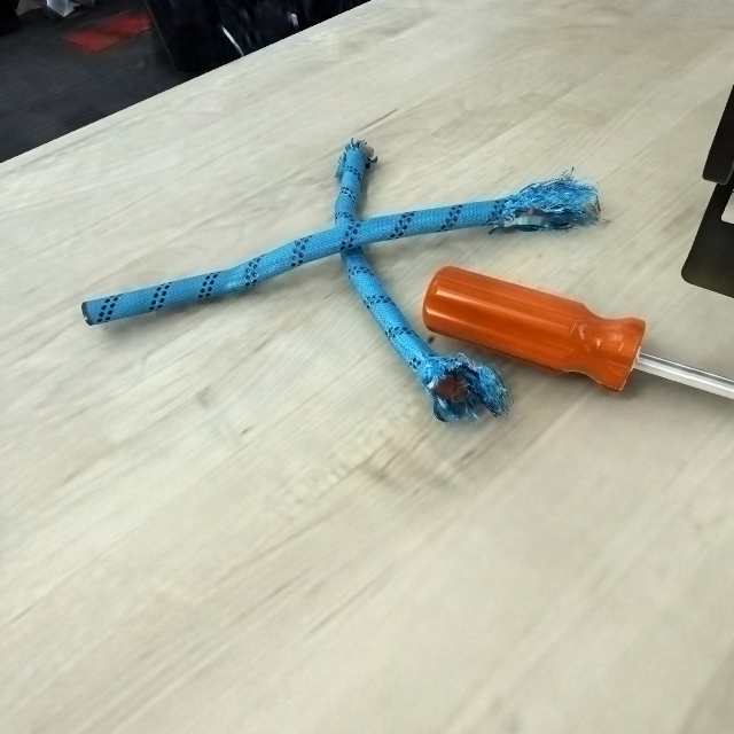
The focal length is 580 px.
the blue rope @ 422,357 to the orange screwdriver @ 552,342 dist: 51 mm
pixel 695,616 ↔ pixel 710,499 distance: 42 mm
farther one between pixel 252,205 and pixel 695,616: pixel 252,205
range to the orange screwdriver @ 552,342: 223 mm
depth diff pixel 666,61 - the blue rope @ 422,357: 194 mm
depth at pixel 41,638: 198 mm
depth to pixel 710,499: 196 mm
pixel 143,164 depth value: 445 mm
